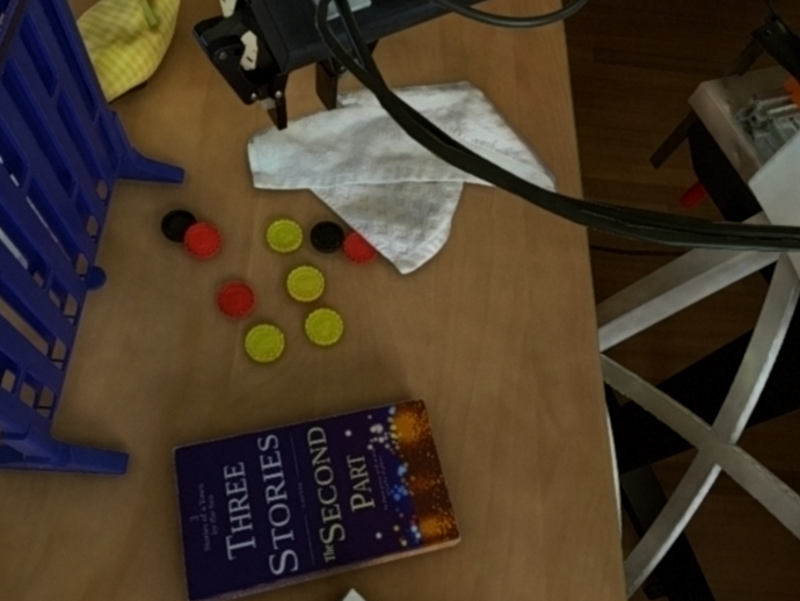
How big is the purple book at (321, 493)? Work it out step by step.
Physical span ≈ 19.0 cm
Edge pixels: (180, 528), (441, 465)
Span in the image = √((441 - 180)² + (528 - 465)²) = 268 px
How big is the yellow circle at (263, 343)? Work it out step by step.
Physical span ≈ 3.1 cm
Edge pixels: (246, 343), (283, 343)
Span in the image = 283 - 246 = 37 px
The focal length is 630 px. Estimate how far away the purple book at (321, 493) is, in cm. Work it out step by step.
Distance = focal length × physical span / span in the image = 630 × 19.0 / 268 = 44.7 cm
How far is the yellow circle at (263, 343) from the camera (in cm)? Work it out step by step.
Distance = focal length × physical span / span in the image = 630 × 3.1 / 37 = 52.8 cm
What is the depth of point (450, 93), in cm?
66.1
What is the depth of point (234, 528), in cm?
43.6
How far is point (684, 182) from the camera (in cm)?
158.8
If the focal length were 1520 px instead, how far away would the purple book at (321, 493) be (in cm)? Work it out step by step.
Distance = focal length × physical span / span in the image = 1520 × 19.0 / 268 = 107.8 cm
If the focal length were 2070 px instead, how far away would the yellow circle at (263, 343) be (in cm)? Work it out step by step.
Distance = focal length × physical span / span in the image = 2070 × 3.1 / 37 = 173.4 cm
